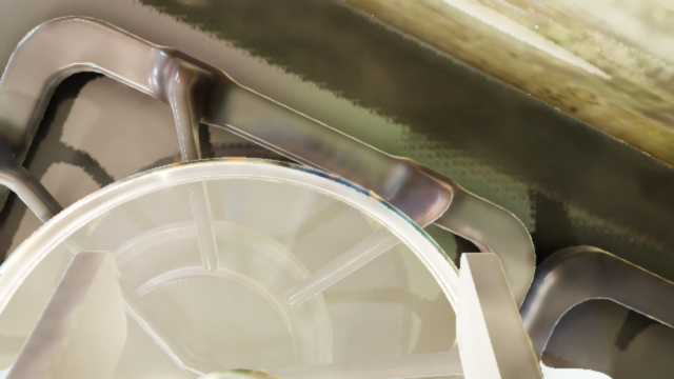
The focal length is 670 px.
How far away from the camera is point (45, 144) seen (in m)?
0.275

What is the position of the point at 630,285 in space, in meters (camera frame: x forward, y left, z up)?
(0.289, -0.127, -0.042)

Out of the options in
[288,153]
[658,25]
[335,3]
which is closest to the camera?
[658,25]

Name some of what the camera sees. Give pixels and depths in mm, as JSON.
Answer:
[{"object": "stove grate", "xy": [36, 63], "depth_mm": 246}]

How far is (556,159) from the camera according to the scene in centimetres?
30.8

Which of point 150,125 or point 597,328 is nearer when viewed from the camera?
point 150,125

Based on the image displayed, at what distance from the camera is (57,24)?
24.5 centimetres

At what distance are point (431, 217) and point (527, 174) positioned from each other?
0.280ft

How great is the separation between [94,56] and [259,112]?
0.064 metres

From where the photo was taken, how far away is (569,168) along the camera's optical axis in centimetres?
30.9

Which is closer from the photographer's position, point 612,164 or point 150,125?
point 150,125

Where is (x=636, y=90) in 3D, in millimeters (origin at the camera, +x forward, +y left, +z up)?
(144, -64, 21)

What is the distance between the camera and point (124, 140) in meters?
0.279

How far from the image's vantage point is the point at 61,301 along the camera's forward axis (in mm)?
108

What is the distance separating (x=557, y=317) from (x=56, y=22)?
0.233 meters

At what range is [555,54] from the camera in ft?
0.468

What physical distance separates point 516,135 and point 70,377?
241 mm

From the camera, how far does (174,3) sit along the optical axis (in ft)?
0.907
